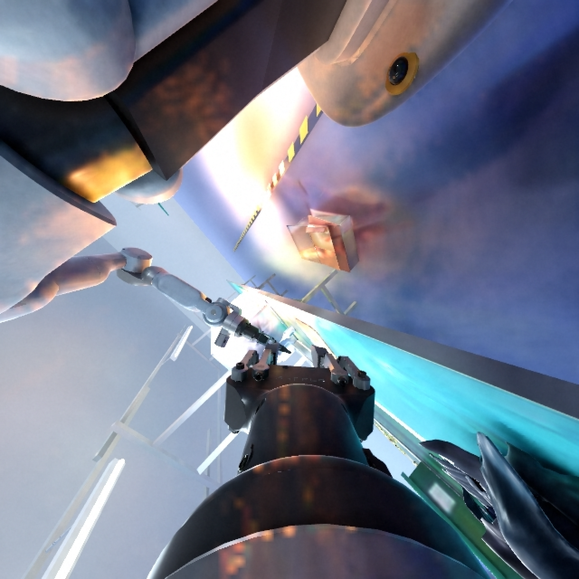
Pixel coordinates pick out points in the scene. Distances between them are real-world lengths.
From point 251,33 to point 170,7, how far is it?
0.127 meters

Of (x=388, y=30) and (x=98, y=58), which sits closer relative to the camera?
(x=98, y=58)

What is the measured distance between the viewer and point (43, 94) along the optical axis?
134 mm

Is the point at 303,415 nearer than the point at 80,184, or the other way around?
the point at 303,415

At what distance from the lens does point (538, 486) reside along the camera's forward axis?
16.3 cm

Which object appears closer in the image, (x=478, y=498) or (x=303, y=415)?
(x=303, y=415)

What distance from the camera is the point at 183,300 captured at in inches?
23.35

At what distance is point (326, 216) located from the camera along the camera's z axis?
129.7cm

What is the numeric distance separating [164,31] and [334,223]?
1092 millimetres

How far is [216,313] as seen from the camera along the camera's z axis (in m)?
0.600

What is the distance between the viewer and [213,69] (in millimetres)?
222

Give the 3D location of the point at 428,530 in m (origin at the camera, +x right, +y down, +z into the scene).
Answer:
(0.022, 0.038, 0.027)

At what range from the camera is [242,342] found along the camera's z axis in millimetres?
932

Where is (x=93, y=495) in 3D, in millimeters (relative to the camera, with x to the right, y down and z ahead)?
(-791, 831, 705)

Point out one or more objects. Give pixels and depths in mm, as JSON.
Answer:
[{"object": "open cardboard box", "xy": [332, 235], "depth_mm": 1194}, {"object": "crumpled dark scrap", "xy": [540, 553], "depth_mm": 140}]

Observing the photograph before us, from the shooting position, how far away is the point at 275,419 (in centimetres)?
6.4

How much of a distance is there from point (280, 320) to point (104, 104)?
916 millimetres

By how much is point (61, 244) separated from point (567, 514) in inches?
22.88
